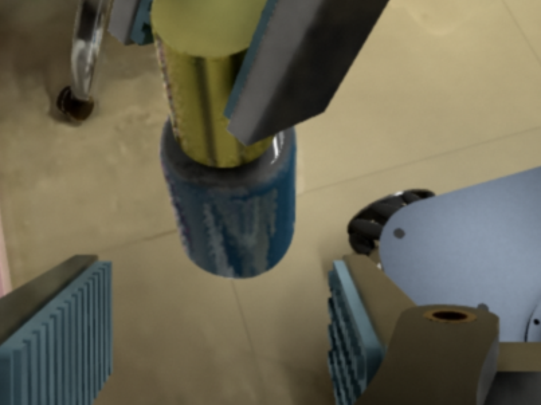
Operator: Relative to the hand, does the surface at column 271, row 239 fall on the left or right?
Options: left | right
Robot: right
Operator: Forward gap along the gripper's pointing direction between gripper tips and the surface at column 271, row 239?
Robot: 0.8 in
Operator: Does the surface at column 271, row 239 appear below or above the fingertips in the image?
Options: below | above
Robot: above
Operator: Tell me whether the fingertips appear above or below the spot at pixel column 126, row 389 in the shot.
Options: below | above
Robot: above
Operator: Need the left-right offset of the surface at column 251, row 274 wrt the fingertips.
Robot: 0.2 in right
